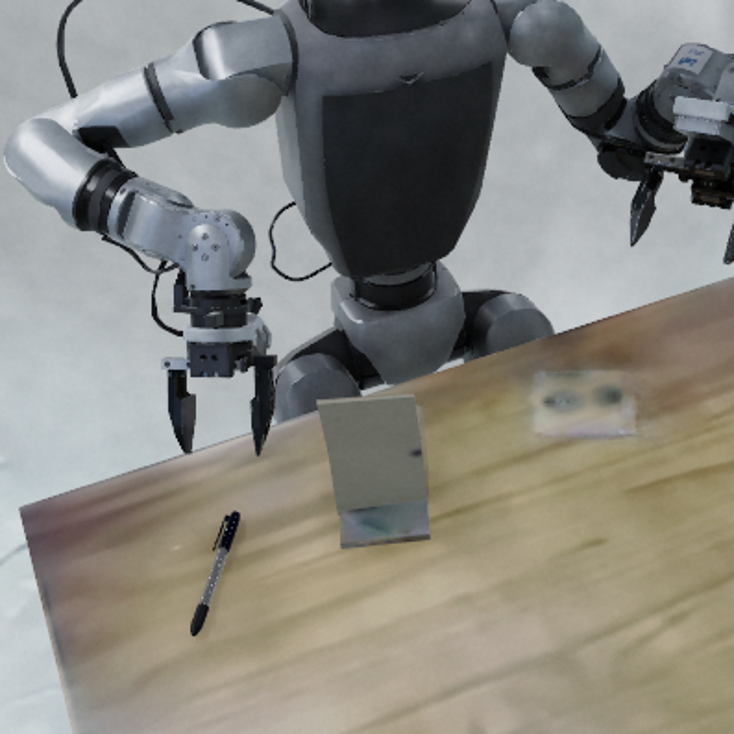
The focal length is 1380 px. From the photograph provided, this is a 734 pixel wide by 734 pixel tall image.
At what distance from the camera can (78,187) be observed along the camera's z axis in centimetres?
119.0

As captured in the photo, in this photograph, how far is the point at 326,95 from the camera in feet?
4.018

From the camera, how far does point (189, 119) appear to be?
4.016ft

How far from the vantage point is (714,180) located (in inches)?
47.30

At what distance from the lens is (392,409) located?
113.1cm

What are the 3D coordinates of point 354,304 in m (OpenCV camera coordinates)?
(-0.014, -0.068, 1.484)

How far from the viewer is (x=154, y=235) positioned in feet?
3.831

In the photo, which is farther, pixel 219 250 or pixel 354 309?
pixel 354 309

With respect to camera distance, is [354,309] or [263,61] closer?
[263,61]

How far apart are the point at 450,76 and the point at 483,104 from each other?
5.4cm

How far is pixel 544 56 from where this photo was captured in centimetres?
128.6

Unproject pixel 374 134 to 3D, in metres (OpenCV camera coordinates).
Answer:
(0.007, -0.212, 1.250)

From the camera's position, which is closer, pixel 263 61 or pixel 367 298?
pixel 263 61

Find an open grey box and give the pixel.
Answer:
(389, 455)

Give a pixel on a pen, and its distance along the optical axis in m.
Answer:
[200, 618], 1.155 m

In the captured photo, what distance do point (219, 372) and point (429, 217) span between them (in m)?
0.307

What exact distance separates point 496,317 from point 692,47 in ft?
1.265

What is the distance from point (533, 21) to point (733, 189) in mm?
240

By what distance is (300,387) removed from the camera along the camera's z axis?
146.2 cm
